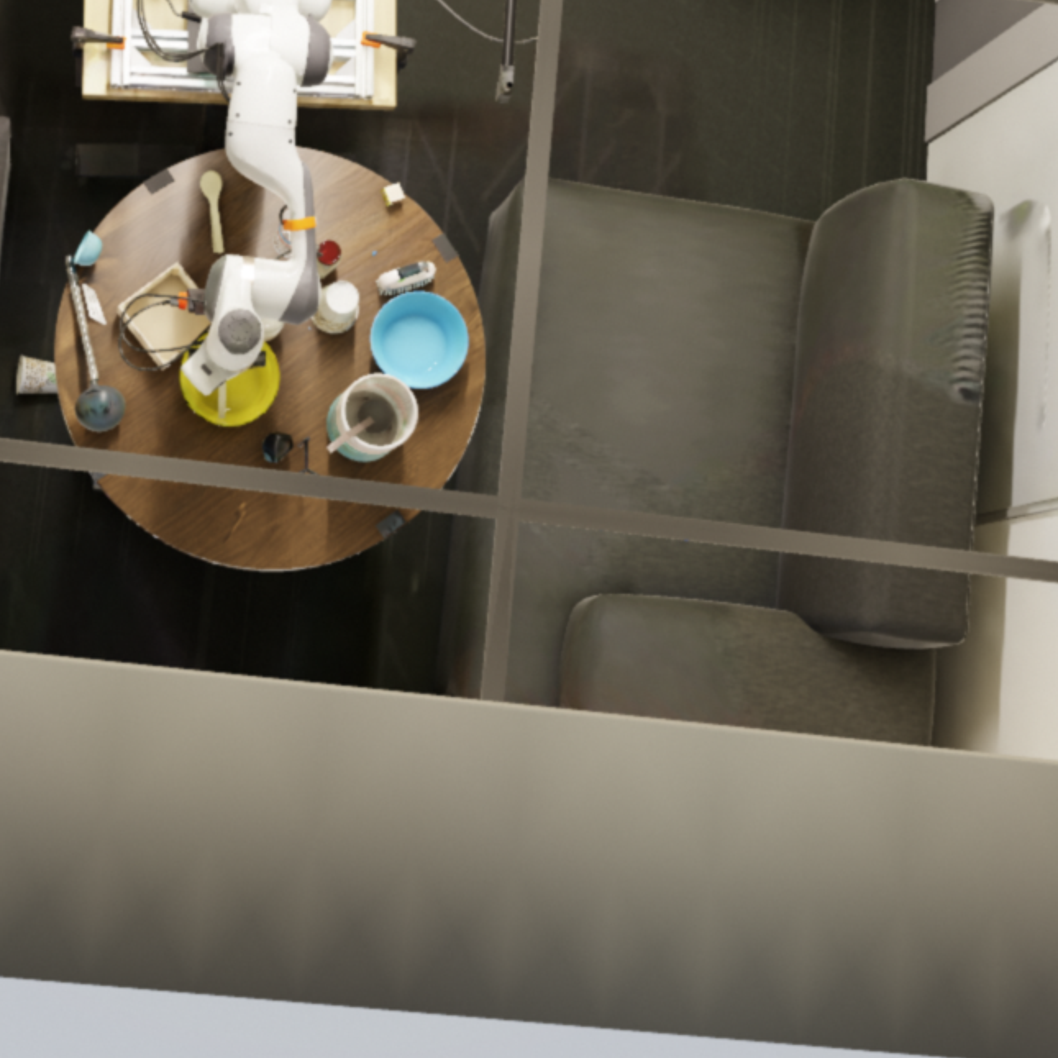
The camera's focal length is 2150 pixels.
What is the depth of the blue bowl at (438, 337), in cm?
383.9
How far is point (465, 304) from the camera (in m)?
3.90
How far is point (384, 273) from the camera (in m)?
3.89
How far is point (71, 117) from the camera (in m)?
4.90
